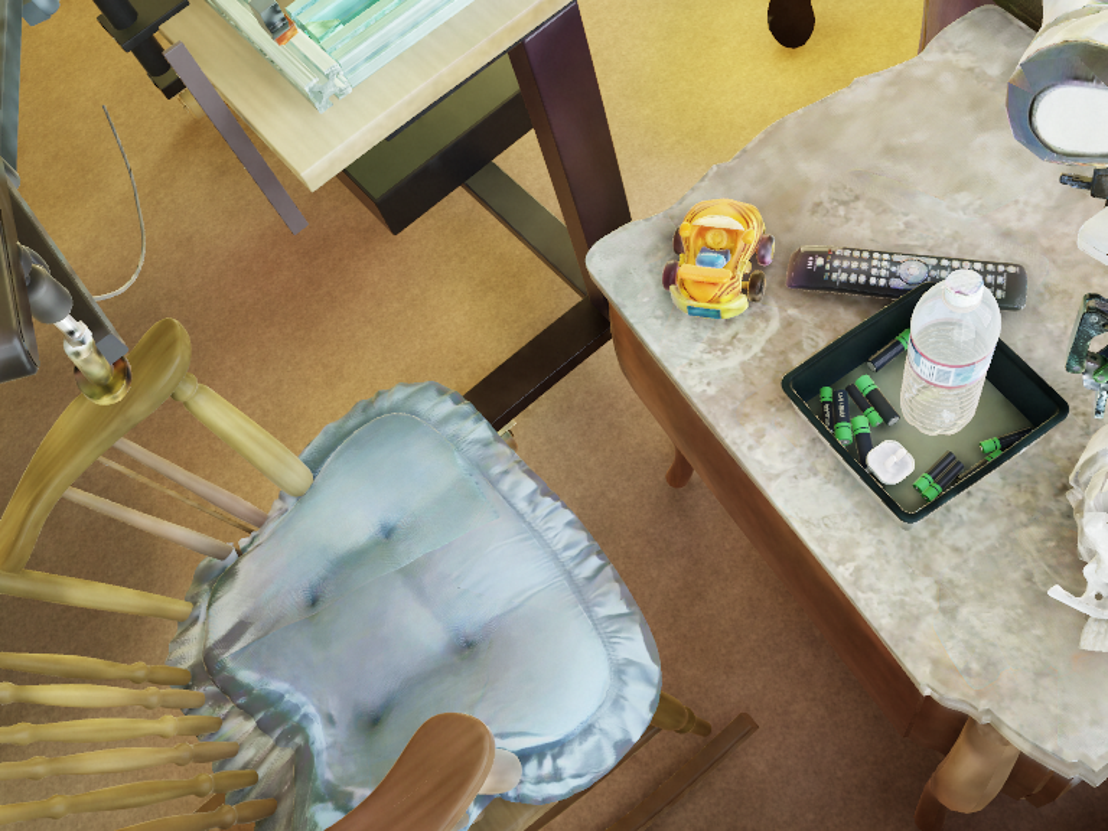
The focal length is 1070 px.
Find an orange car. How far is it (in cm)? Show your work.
Pixel: (701, 270)
Endpoints: (704, 318), (733, 200)
Apparent size = √((733 − 704)² + (318 − 200)²) = 122 px
Actual size ≈ 11.8 cm
Distance = focal length × actual size ÷ apparent size = 1070 × 11.8 ÷ 122 = 103.5 cm
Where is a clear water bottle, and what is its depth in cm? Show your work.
Pixel: (961, 364)
Endpoints: (907, 353), (989, 365)
Apparent size = √((989 − 907)² + (365 − 353)²) = 83 px
Actual size ≈ 6.1 cm
Distance = focal length × actual size ÷ apparent size = 1070 × 6.1 ÷ 83 = 78.6 cm
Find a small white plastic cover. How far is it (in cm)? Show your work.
Pixel: (885, 456)
Endpoints: (877, 447), (904, 478)
Apparent size = √((904 − 877)² + (478 − 447)²) = 41 px
Actual size ≈ 3.5 cm
Distance = focal length × actual size ÷ apparent size = 1070 × 3.5 ÷ 41 = 91.3 cm
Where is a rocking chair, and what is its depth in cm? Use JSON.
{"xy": [26, 520], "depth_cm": 98.4}
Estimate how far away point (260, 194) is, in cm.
204.7
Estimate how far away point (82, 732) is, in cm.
92.4
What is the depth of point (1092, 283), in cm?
97.2
